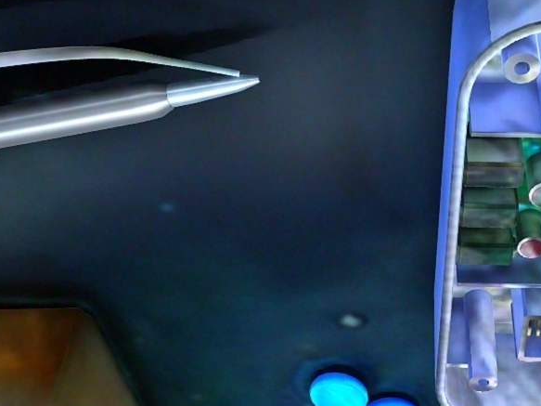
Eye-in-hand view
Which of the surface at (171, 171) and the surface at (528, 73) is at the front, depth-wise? the surface at (528, 73)
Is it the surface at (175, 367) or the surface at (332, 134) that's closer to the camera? the surface at (332, 134)
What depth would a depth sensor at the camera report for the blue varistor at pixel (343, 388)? 246 mm
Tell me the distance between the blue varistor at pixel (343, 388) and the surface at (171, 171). 69 mm
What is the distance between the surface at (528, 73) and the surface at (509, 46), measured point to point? 5 mm
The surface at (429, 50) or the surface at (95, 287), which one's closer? the surface at (429, 50)
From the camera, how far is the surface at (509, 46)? 160 mm
